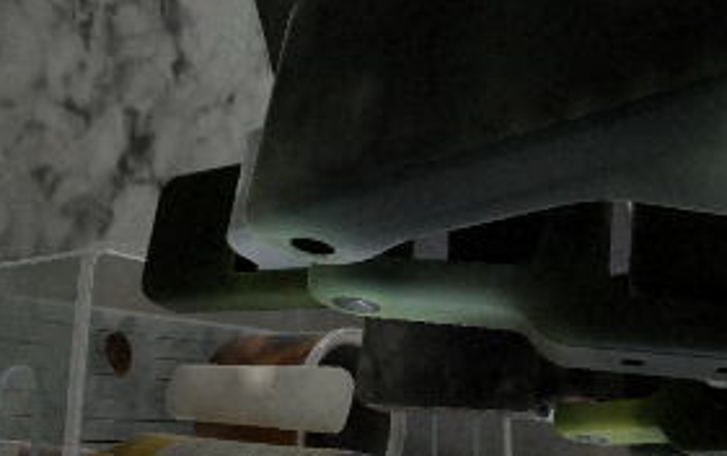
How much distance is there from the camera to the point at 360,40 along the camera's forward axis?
3.47 inches

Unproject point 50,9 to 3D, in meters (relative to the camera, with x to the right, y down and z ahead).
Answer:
(-0.140, -0.098, 0.394)

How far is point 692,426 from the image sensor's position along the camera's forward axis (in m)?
0.139

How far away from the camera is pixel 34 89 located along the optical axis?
0.383 metres

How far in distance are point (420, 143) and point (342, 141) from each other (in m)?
0.010

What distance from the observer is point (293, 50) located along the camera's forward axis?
97mm

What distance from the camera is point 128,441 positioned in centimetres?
38.6

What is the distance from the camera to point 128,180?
42.2 centimetres

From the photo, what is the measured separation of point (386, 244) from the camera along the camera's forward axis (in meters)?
0.091

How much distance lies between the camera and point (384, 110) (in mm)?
81

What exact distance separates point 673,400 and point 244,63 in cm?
38.8

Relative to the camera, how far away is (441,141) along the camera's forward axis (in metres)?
0.074

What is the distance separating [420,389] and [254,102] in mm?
347

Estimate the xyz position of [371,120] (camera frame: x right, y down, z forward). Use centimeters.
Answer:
(0.0, -1.0, 8.2)

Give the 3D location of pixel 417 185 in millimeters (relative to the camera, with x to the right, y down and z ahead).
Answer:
(4, -4, 78)

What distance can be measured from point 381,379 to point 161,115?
293 mm

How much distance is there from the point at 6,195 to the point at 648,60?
347 mm
